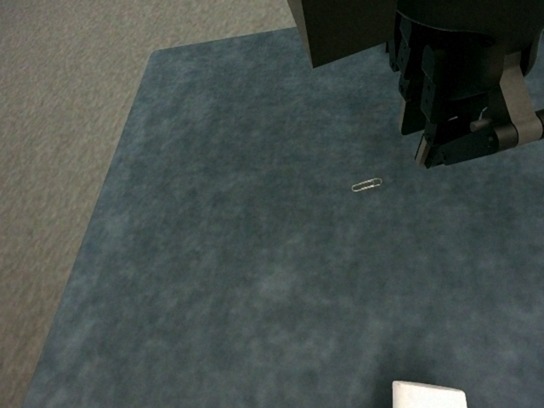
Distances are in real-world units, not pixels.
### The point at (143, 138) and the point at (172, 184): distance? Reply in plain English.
In the real scene, the point at (143, 138) and the point at (172, 184) are separated by 91mm, point to point.

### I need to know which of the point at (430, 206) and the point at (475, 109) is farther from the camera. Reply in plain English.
Between the point at (430, 206) and the point at (475, 109), the object deeper in the scene is the point at (430, 206).

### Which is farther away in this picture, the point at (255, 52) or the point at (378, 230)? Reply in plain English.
Looking at the point at (255, 52) and the point at (378, 230), the one further back is the point at (255, 52).

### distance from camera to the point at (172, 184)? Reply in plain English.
Looking through the camera, the point at (172, 184) is about 353mm away.

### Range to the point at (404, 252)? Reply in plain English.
The camera sees the point at (404, 252) at a depth of 260mm.

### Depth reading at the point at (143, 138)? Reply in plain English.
Along the camera's viewing axis, the point at (143, 138) is 397mm out.

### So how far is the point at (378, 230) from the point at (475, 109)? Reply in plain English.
The actual distance between the point at (378, 230) and the point at (475, 109) is close to 129mm.

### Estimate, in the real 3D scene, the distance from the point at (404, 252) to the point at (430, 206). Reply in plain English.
Straight-line distance, the point at (404, 252) to the point at (430, 206): 48mm.

